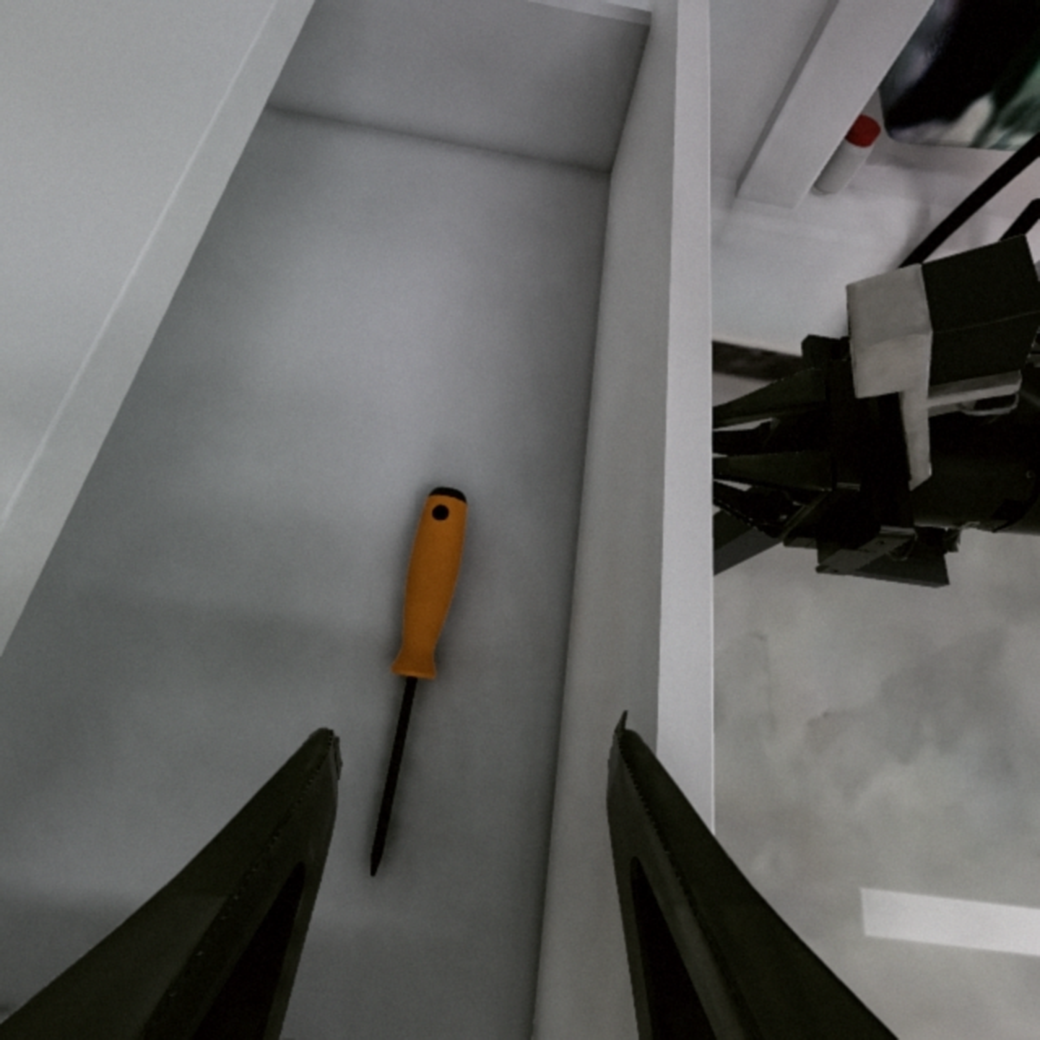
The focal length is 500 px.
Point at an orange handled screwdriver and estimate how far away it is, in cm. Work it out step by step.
Location: (421, 631)
Edge pixels: (372, 876), (449, 487)
Apparent span = √((449 − 372)² + (876 − 487)²) = 397 px
Physical span ≈ 17.6 cm
Depth = focal length × physical span / apparent span = 500 × 17.6 / 397 = 22.2 cm
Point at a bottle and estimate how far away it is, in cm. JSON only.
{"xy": [860, 150], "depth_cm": 67.8}
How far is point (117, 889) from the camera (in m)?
0.211
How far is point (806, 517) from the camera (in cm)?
24.0
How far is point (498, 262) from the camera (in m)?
0.346
